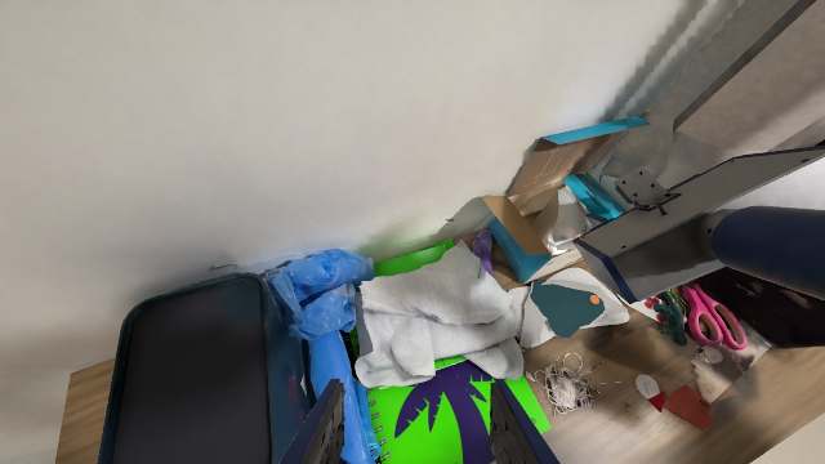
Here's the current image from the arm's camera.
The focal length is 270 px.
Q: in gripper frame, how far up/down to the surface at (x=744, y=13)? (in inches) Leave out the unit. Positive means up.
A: 10.8
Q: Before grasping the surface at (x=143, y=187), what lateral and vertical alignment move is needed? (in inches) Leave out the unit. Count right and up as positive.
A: -7.4, 4.0
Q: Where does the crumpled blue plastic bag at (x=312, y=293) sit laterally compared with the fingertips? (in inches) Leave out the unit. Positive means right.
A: -4.9
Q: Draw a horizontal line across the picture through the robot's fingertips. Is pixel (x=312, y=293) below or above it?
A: above
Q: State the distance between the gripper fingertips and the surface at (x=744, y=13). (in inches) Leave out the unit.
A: 17.3
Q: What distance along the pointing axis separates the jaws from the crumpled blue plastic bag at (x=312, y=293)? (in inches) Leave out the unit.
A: 8.8
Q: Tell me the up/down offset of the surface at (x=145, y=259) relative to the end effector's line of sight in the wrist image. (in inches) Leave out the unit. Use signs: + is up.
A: 1.7
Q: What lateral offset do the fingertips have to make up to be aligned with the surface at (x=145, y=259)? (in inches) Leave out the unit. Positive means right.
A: -9.7
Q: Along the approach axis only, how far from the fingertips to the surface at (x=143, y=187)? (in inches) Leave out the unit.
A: 3.2
